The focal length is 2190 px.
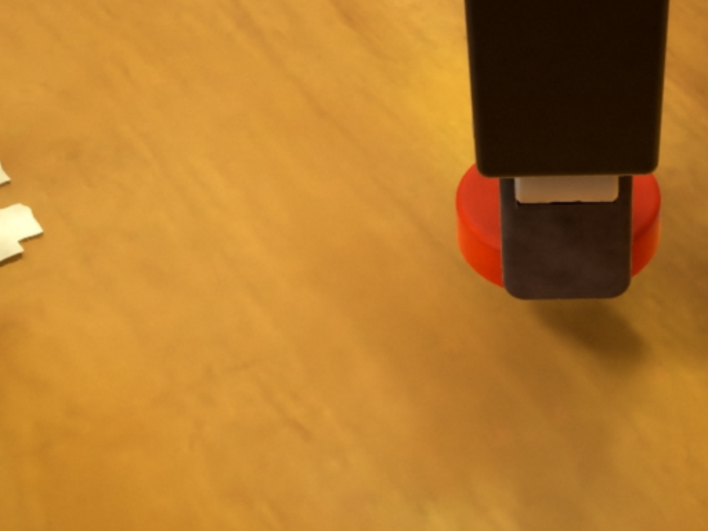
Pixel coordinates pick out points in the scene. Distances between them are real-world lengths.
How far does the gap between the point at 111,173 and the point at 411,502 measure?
0.383ft

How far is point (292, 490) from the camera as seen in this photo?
0.374 metres

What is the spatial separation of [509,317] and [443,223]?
32mm

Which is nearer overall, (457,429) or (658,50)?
(658,50)

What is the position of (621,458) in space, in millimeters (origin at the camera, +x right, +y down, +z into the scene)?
(46, 33, 375)

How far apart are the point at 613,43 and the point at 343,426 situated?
0.115 meters

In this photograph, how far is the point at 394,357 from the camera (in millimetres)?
399

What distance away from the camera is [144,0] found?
19.82 inches

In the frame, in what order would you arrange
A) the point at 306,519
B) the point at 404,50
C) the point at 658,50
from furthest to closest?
the point at 404,50 → the point at 306,519 → the point at 658,50

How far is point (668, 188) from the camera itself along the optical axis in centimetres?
43.3

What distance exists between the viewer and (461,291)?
0.413 m

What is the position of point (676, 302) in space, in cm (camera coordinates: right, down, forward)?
(6.0, 0.7, 40.6)

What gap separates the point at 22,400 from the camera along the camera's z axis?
39.7 centimetres

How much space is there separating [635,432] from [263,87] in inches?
5.24

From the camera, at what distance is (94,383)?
400 millimetres

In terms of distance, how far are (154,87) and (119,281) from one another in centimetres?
6.7

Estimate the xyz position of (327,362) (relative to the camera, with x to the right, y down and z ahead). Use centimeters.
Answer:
(-0.5, 1.8, 40.0)

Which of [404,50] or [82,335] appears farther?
[404,50]

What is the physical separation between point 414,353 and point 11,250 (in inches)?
3.40

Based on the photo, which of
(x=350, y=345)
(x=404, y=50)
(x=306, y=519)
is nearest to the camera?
(x=306, y=519)

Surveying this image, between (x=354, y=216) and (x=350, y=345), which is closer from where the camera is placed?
(x=350, y=345)

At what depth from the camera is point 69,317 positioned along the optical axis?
41.5 cm

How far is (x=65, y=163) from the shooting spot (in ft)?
1.492
